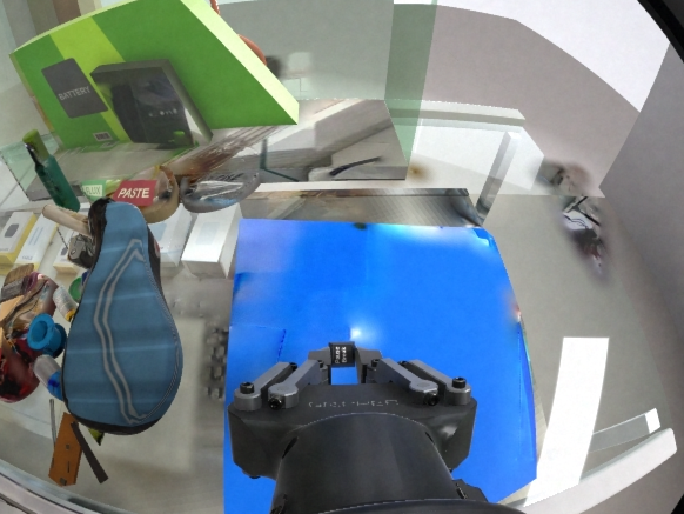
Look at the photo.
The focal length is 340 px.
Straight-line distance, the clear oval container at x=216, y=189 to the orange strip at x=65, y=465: 0.336m.
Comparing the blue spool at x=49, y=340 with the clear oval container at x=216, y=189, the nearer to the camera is the blue spool.
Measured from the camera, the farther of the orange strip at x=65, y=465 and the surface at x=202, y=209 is the surface at x=202, y=209.
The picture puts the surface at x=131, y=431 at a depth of 0.206m.
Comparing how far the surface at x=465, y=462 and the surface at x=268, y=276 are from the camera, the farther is the surface at x=268, y=276.
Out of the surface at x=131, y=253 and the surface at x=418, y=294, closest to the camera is the surface at x=131, y=253.
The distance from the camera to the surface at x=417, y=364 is 0.143m.
